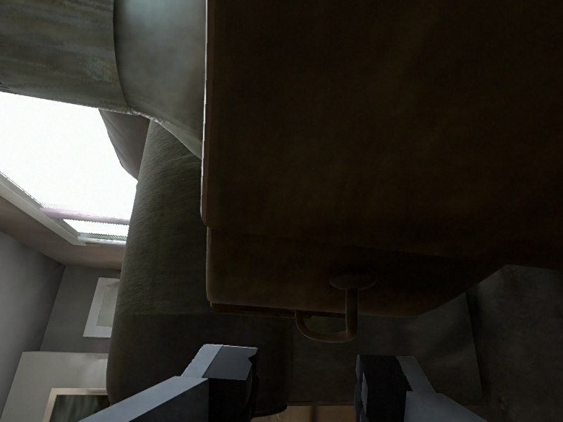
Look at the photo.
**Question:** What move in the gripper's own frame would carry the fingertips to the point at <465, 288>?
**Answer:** Right 2.5 inches, then up 0.3 inches, then forward 1.9 inches.

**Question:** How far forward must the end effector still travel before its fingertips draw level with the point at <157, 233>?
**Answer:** 13.5 inches.

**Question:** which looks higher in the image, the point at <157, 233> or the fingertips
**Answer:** The point at <157, 233>.

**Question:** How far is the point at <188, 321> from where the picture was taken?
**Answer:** 15.5 inches.

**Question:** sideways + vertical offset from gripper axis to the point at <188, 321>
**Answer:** Left 6.1 inches, then down 4.5 inches.

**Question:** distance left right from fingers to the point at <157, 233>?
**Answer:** Left 8.5 inches.

